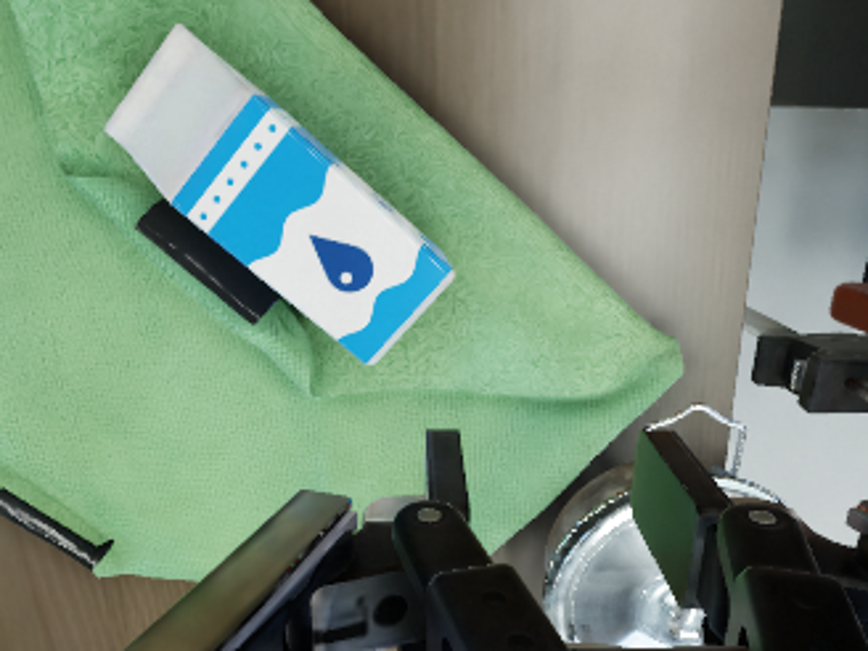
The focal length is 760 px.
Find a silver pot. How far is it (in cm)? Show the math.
Position in the image: (602, 488)
Edges: (542, 583), (624, 463)
Size in pixels = √((624 - 542)² + (583 - 463)²) = 145 px
Real size ≈ 5.6 cm
Distance = focal length × real size / size in pixels = 760 × 5.6 / 145 = 29.4 cm
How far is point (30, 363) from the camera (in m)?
0.282
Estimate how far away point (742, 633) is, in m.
0.102
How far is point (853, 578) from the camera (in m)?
0.117
